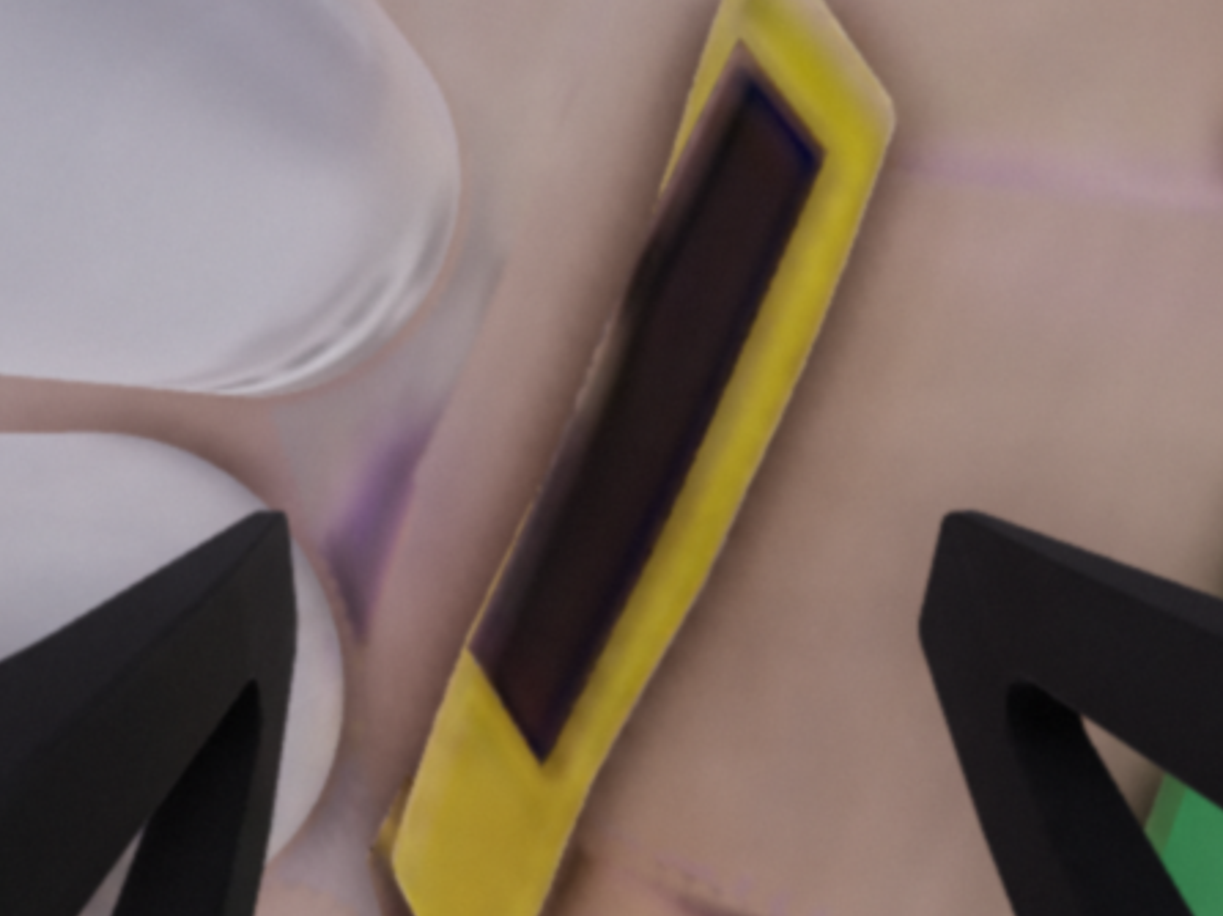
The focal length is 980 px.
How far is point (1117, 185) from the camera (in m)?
0.136
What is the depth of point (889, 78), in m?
0.145
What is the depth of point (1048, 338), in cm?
13.6
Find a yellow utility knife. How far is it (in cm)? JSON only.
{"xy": [541, 725], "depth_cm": 13.2}
